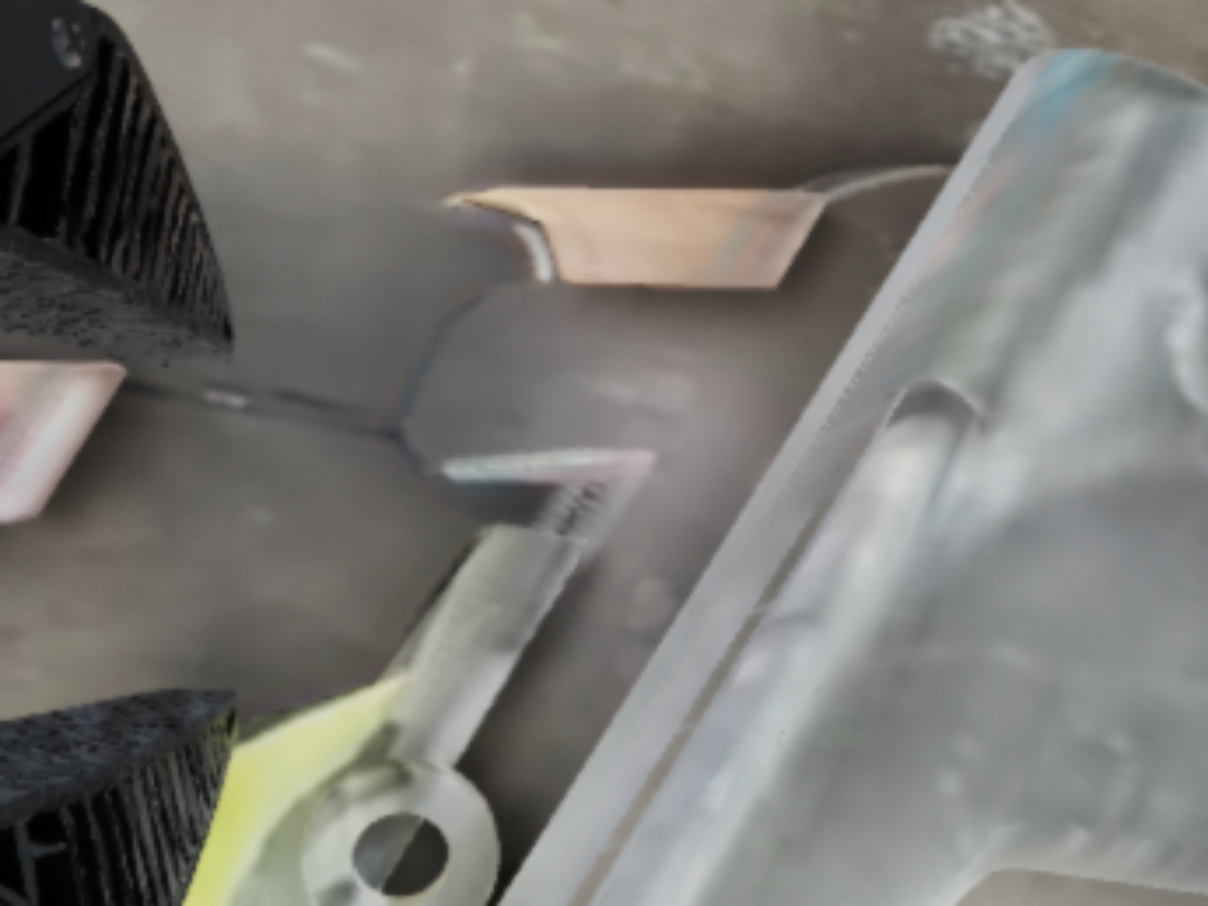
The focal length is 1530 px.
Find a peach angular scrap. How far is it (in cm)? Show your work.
Pixel: (677, 250)
Endpoints: (646, 189), (646, 286)
Size in pixels = 286 - 189 = 97 px
Real size ≈ 1.4 cm
Depth = focal length × real size / size in pixels = 1530 × 1.4 / 97 = 22.1 cm
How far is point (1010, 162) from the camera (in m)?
0.196
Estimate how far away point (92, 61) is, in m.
0.145
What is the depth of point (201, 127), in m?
0.220
